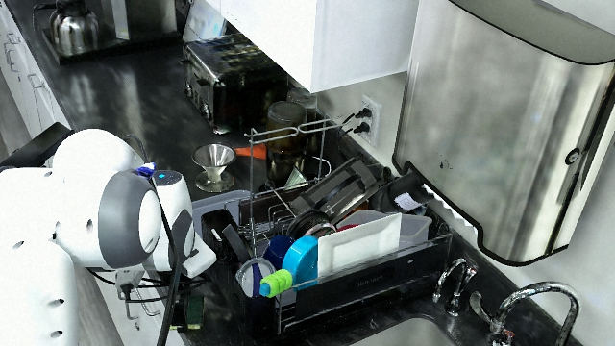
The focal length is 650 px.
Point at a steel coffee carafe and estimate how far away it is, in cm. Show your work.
Location: (74, 25)
Edge pixels: (33, 23), (97, 23)
Span in pixels = 97 − 33 = 64 px
Actual span ≈ 20.6 cm
Distance from the camera = focal length × actual span ÷ span in pixels = 650 × 20.6 ÷ 64 = 209.2 cm
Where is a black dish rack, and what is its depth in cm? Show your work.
Location: (394, 278)
Edge pixels: (268, 340), (450, 244)
Span in pixels = √((450 − 268)² + (340 − 244)²) = 206 px
Actual span ≈ 42.0 cm
Distance from the camera = focal length × actual span ÷ span in pixels = 650 × 42.0 ÷ 206 = 132.5 cm
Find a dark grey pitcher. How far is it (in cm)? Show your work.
Location: (330, 193)
Edge pixels: (324, 177), (350, 211)
Span in pixels = √((350 − 324)² + (211 − 177)²) = 43 px
Actual span ≈ 9.3 cm
Distance from the camera = focal length × actual span ÷ span in pixels = 650 × 9.3 ÷ 43 = 140.6 cm
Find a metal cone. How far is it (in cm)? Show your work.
Location: (219, 181)
Edge pixels: (212, 143), (219, 192)
Span in pixels = √((219 − 212)² + (192 − 143)²) = 49 px
Actual span ≈ 13.1 cm
Distance from the camera = focal length × actual span ÷ span in pixels = 650 × 13.1 ÷ 49 = 173.8 cm
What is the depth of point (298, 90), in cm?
178.2
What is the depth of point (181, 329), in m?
1.290
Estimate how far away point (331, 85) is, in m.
1.213
